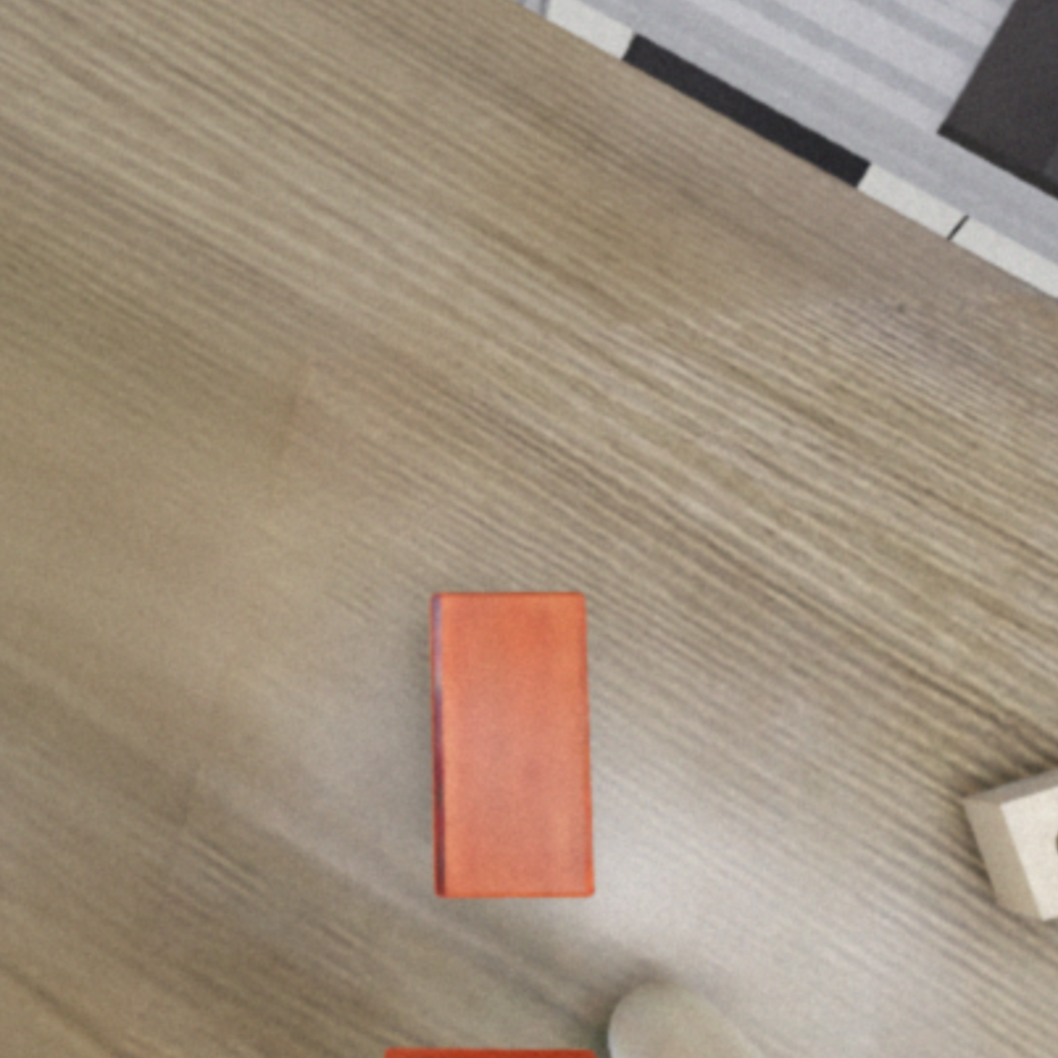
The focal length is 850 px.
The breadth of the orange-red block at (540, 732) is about 3.1 centimeters.
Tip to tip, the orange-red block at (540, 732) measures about 5.9 centimeters.
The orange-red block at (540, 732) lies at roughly 16.6 centimeters from the camera.
